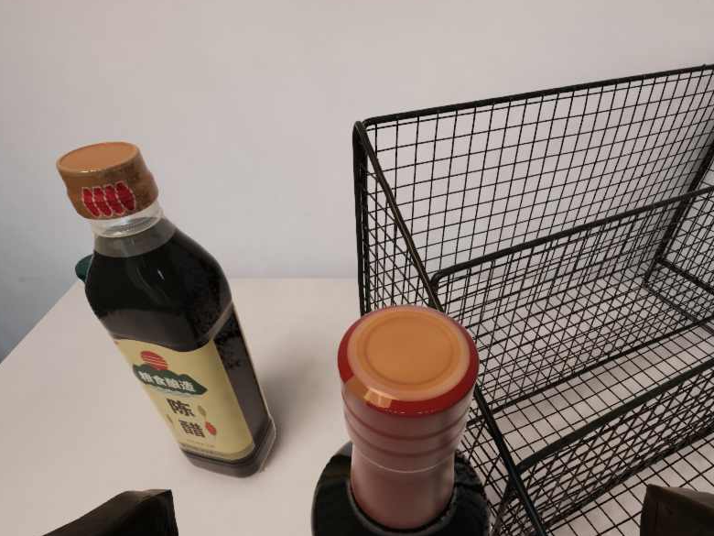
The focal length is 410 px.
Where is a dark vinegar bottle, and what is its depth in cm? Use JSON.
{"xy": [215, 397], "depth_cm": 24.6}
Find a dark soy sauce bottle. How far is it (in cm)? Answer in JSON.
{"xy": [429, 362], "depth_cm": 8.8}
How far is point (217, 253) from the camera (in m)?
0.475
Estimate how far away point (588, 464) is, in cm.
32.2
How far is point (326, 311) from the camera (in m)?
0.453
